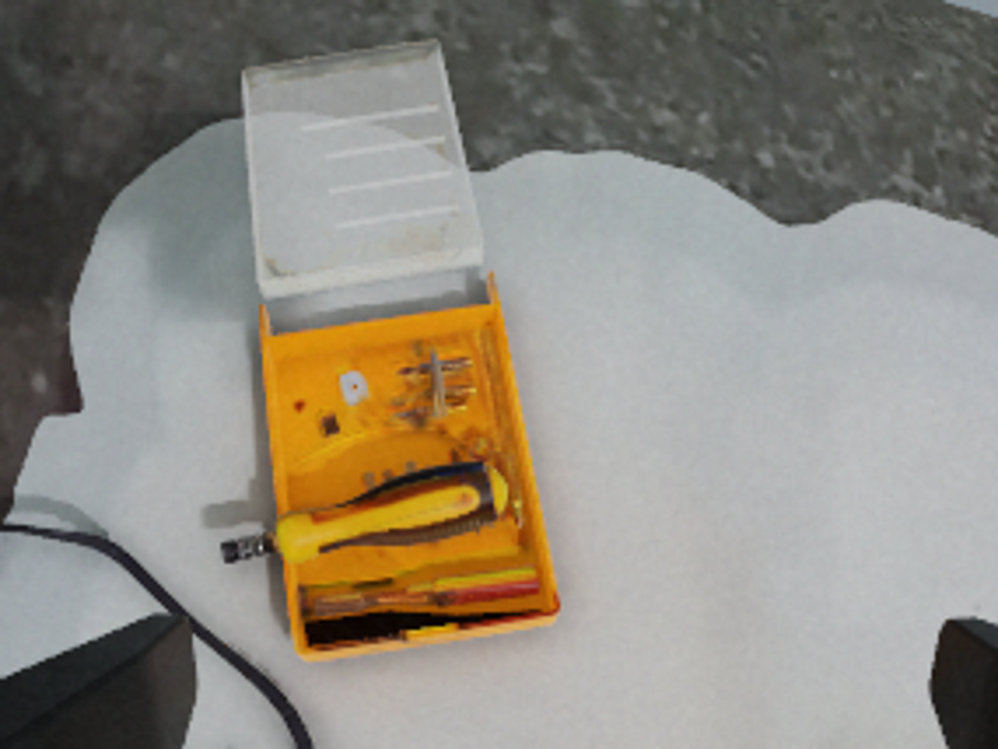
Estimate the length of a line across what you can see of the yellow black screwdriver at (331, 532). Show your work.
Real size ≈ 9.4 cm
Edge pixels: (226, 563), (506, 483)
Size in the image = √((506 - 226)² + (563 - 483)²) = 291 px
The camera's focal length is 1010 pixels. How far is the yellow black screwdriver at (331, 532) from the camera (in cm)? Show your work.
Distance from the camera = focal length × real size / size in the image = 1010 × 9.4 / 291 = 32.6 cm
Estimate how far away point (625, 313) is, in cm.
37.9
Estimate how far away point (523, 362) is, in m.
0.37
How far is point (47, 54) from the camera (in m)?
0.42
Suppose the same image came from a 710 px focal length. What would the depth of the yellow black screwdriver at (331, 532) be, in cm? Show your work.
Distance from the camera = focal length × real size / size in the image = 710 × 9.4 / 291 = 22.9 cm
